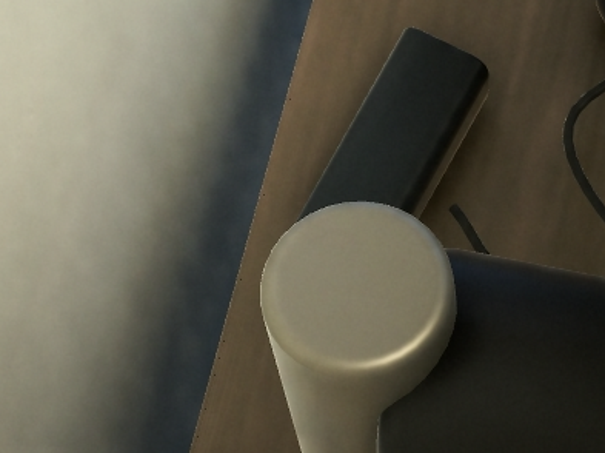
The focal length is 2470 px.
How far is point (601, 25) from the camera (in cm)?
102.2
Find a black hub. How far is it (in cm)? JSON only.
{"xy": [431, 102], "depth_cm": 97.4}
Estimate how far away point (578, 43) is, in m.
1.02
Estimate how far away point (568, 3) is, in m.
1.03
